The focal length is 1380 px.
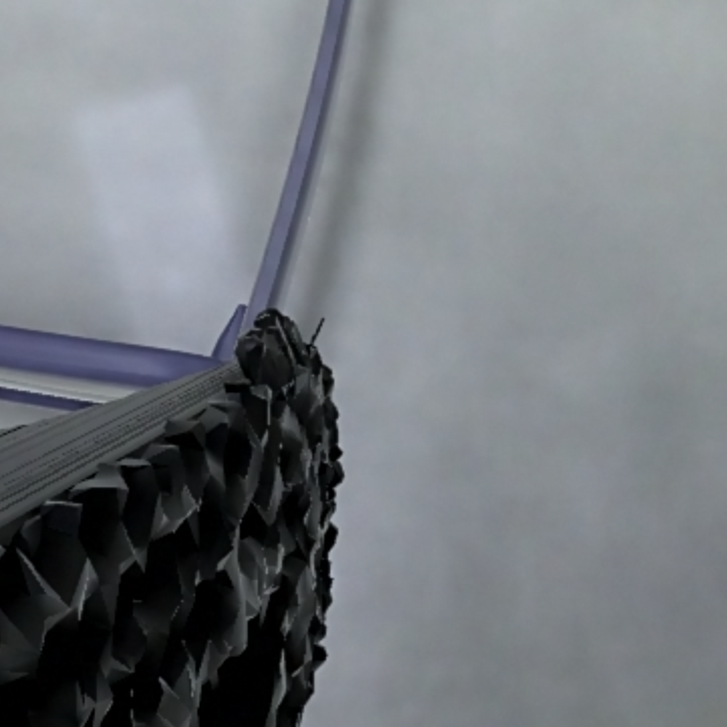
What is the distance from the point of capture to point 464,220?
212mm

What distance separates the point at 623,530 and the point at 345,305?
54mm

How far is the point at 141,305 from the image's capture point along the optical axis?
0.212m

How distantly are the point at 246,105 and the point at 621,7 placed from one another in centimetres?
6.1

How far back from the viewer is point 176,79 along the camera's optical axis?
215 millimetres

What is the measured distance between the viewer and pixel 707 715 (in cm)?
20.4

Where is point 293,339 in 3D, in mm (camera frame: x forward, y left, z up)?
(94, 5, 2)

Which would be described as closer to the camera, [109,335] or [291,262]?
[291,262]

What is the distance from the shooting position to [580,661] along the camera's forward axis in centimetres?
20.5

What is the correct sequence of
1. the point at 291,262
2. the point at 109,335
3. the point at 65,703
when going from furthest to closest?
the point at 109,335 > the point at 291,262 > the point at 65,703

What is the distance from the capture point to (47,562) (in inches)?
1.92

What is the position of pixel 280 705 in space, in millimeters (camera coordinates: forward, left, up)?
(90, 5, -22)

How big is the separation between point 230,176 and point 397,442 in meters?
0.048

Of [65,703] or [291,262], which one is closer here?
[65,703]

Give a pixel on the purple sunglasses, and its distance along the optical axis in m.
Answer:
[9, 373], 0.186 m

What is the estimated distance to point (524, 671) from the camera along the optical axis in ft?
0.672

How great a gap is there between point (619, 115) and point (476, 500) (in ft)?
0.209

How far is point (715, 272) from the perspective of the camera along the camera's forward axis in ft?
0.688
